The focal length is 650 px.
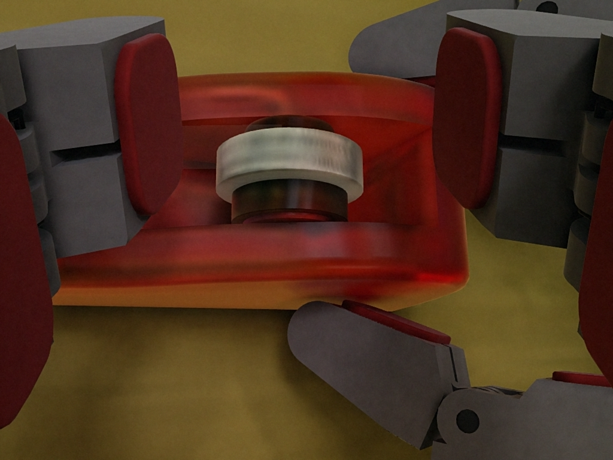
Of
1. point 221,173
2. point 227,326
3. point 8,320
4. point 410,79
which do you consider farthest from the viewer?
point 227,326

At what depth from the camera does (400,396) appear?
0.575ft

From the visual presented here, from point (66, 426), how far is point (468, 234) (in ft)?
0.537

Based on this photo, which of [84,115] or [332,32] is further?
[332,32]

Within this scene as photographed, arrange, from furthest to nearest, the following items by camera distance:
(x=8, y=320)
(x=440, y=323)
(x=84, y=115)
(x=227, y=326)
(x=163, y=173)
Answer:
(x=440, y=323)
(x=227, y=326)
(x=163, y=173)
(x=84, y=115)
(x=8, y=320)

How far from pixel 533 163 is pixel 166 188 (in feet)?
0.222

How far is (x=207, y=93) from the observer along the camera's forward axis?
174 mm

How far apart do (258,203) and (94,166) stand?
6.0cm

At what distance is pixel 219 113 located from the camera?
172mm

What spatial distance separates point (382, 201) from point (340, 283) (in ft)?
0.130

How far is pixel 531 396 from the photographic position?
159 mm

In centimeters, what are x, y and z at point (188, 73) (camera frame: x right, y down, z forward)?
(-4.2, -5.6, 23.2)

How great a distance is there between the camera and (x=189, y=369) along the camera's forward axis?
0.688 ft

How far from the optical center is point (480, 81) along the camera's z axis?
0.108 m

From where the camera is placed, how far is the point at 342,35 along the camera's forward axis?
261mm

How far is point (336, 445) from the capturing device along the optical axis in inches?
8.76

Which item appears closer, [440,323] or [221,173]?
[221,173]

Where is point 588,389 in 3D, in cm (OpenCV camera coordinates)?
(6.7, 3.8, 15.5)

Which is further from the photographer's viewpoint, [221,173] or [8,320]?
[221,173]

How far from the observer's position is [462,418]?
166mm

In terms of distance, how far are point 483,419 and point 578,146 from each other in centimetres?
8.7

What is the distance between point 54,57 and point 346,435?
168mm

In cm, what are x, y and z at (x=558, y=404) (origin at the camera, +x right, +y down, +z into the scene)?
(6.1, 4.2, 15.6)
